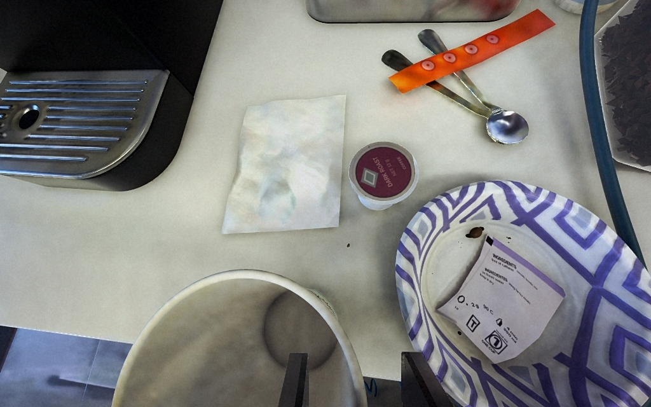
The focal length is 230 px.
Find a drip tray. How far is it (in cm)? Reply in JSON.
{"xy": [123, 108], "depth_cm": 21.3}
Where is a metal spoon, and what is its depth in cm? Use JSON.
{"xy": [503, 119], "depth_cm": 20.6}
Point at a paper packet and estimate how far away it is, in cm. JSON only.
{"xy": [522, 308], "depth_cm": 16.4}
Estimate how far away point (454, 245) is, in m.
0.19
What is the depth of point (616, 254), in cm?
14.4
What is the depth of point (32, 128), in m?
0.22
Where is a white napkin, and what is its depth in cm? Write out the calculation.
Position in the image: (302, 185)
Edge pixels: (237, 161), (341, 167)
Size in pixels = sqrt((341 - 237)^2 + (167 - 161)^2) = 104 px
True size: about 10.4 cm
Distance = focal length * true size / size in pixels = 230 * 10.4 / 104 = 23.0 cm
